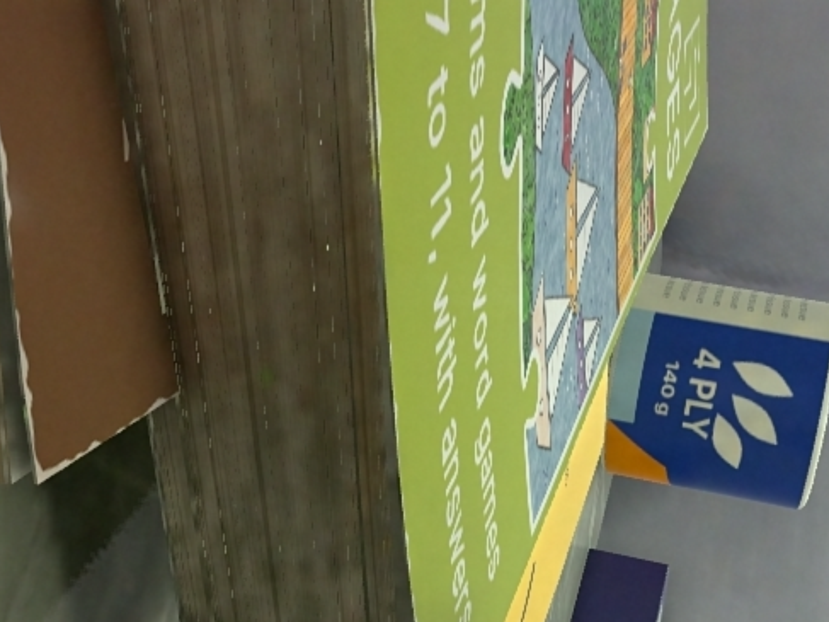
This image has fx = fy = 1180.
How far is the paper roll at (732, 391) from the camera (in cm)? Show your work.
True span ≈ 10.4 cm
Opposite edges: (609, 369), (828, 409)
Span in pixels = √((828 − 609)² + (409 − 369)²) = 223 px
Distance from the camera = focal length × true span ÷ span in pixels = 1180 × 10.4 ÷ 223 = 55.0 cm
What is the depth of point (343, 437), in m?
0.108
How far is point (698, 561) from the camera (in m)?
0.664
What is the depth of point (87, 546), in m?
0.136
